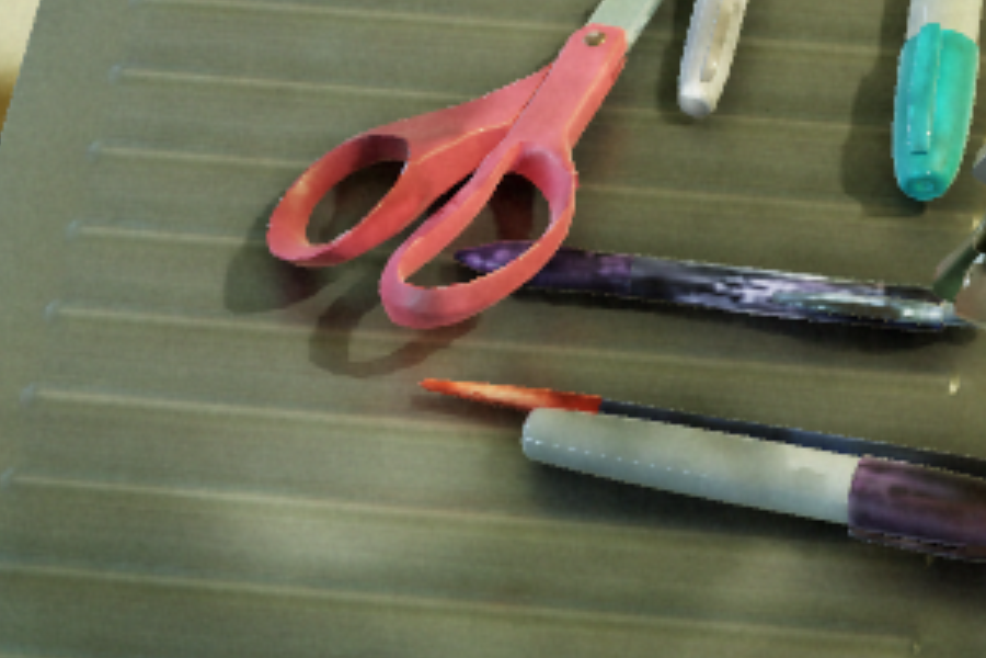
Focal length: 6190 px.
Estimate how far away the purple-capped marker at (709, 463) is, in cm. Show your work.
Actual size ≈ 8.6 cm
Endpoints: (523, 430), (847, 489)
Size in pixels = √((847 − 523)² + (489 − 430)²) = 329 px
Depth = focal length × actual size / size in pixels = 6190 × 8.6 / 329 = 161.8 cm
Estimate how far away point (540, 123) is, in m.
1.645
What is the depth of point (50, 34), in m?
1.694
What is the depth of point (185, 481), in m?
1.588
